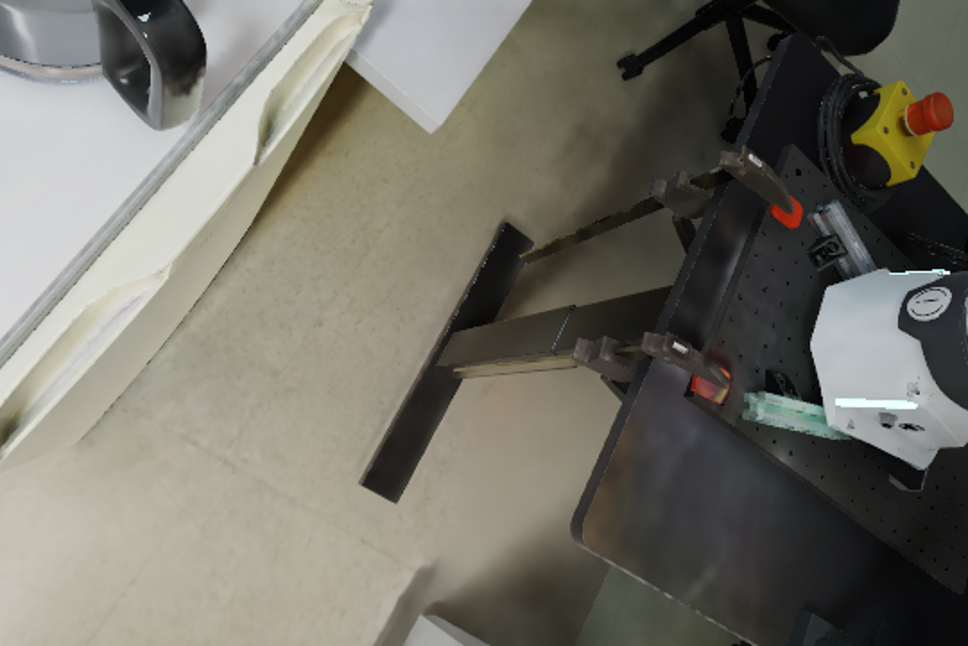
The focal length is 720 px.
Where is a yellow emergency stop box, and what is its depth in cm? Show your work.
Position in the image: (884, 149)
Opposite edges: (882, 86), (913, 177)
Span in the image = √((913 - 882)² + (177 - 86)²) = 96 px
Physical span ≈ 10.6 cm
Depth = focal length × physical span / span in the image = 720 × 10.6 / 96 = 79.5 cm
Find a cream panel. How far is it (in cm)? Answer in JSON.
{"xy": [83, 314], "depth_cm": 49.1}
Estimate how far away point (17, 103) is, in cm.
47.5
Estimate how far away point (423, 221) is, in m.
1.506
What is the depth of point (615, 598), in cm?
163.3
